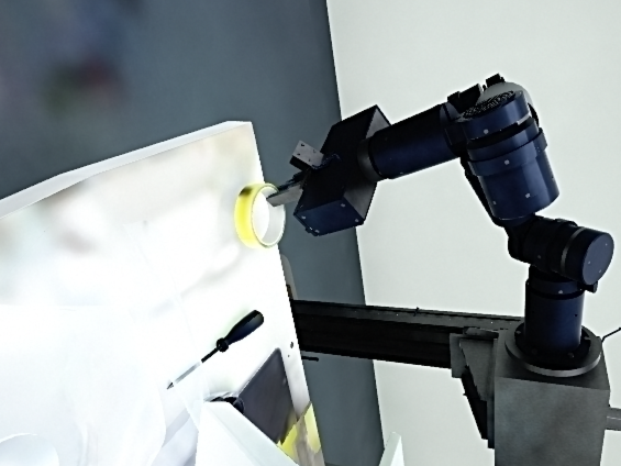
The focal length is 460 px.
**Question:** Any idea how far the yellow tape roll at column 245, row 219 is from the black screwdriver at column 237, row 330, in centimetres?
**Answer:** 16.2 cm

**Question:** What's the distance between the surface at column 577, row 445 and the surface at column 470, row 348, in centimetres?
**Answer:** 29.7 cm

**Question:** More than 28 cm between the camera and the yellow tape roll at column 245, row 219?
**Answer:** yes

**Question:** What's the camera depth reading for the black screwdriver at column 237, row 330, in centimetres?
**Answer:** 63.9 cm

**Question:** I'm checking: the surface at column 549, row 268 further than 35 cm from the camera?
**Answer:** yes

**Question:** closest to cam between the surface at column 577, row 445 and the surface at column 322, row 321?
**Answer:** the surface at column 577, row 445

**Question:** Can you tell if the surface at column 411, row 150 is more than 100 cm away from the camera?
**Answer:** no

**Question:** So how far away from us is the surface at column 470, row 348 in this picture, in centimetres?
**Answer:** 111.1 cm

